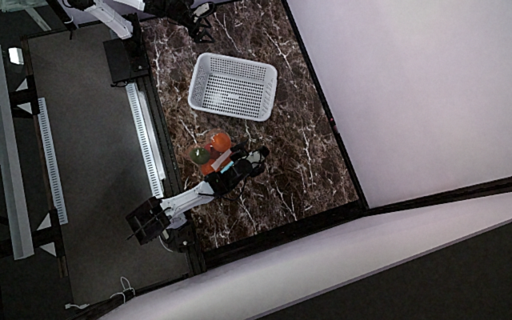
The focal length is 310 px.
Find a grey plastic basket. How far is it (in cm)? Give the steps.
Pixel: (207, 62)
Edge pixels: (192, 78), (275, 95)
Span in pixels = √((275 − 192)² + (95 − 78)²) = 85 px
True span ≈ 35.7 cm
Depth = focal length × true span ÷ span in pixels = 310 × 35.7 ÷ 85 = 130.2 cm
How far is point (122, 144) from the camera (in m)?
1.338
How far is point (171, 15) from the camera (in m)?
1.175
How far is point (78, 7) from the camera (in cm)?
110.0
